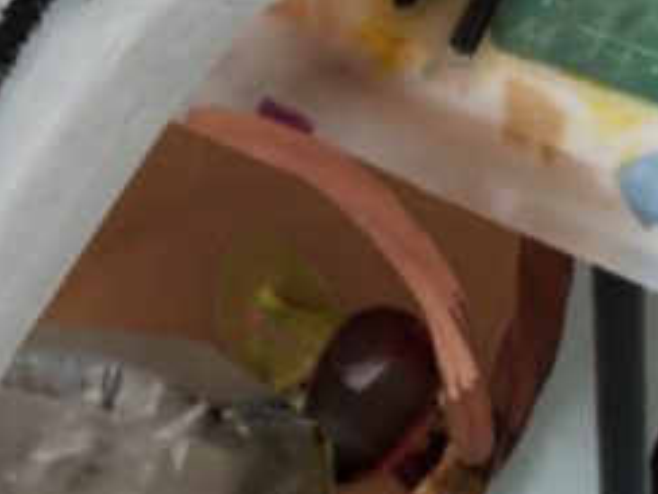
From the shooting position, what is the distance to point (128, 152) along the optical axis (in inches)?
56.12

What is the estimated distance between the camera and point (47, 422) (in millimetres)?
2372

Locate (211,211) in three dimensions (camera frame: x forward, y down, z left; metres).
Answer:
(2.496, -0.015, 0.052)

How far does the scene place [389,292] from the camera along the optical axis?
8.090 feet

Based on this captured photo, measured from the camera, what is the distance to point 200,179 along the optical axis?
249.4 centimetres

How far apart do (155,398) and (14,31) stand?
988mm

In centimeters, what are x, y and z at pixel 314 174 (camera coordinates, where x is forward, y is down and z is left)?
(223.8, -2.9, 0.6)

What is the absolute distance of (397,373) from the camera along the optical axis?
7.864 feet

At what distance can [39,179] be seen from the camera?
1.40m

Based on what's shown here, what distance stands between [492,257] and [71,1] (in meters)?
1.04

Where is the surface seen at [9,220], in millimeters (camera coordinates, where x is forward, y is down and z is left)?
(1407, -7, 80)

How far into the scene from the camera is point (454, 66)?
170.2 cm

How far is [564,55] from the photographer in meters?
1.70

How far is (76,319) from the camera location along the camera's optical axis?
2480mm
